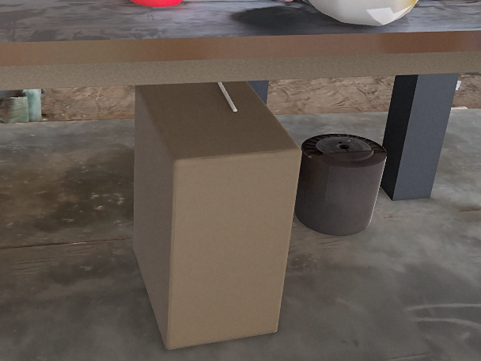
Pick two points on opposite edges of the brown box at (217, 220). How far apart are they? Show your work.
True size ≈ 65.2 cm
Edge pixels: (217, 83), (217, 341)
Apparent size = 341 - 83 = 258 px
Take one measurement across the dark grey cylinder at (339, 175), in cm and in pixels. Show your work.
True size ≈ 32.3 cm
Edge pixels: (330, 235), (346, 134)
Apparent size = sqrt((346 - 330)^2 + (235 - 134)^2) = 102 px
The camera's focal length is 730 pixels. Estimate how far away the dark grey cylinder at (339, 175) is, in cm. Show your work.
Depth = focal length * true size / apparent size = 730 * 32.3 / 102 = 231.2 cm
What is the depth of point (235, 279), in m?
1.75
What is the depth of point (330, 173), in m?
2.15
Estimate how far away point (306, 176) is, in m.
2.22
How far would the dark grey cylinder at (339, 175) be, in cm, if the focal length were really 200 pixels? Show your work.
Depth = focal length * true size / apparent size = 200 * 32.3 / 102 = 63.3 cm
